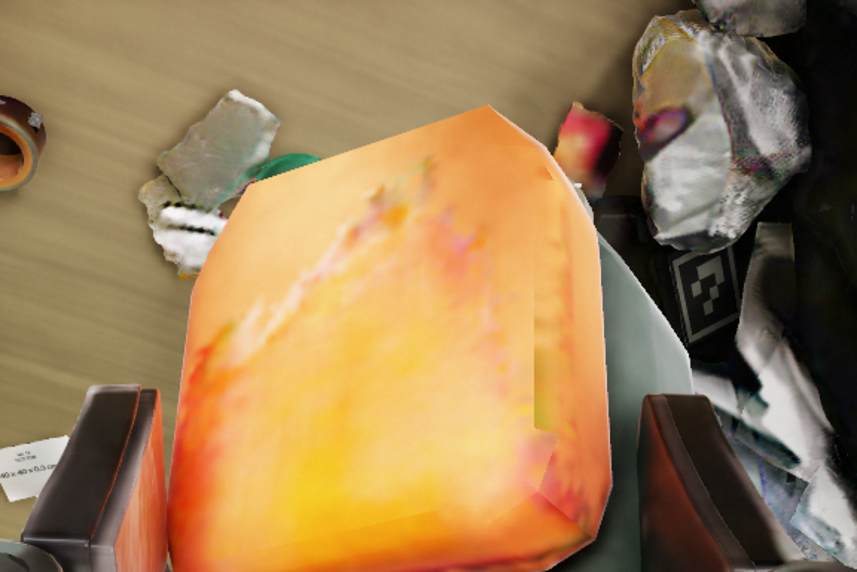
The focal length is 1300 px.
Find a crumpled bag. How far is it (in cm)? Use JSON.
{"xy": [698, 200], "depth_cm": 62.5}
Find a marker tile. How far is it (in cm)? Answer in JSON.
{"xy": [701, 316], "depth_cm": 68.6}
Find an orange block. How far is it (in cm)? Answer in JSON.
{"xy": [350, 453], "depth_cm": 13.6}
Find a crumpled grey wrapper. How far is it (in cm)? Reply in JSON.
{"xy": [222, 161], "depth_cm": 65.8}
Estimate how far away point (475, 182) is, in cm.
14.9
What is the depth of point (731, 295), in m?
0.681
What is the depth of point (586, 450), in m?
0.131
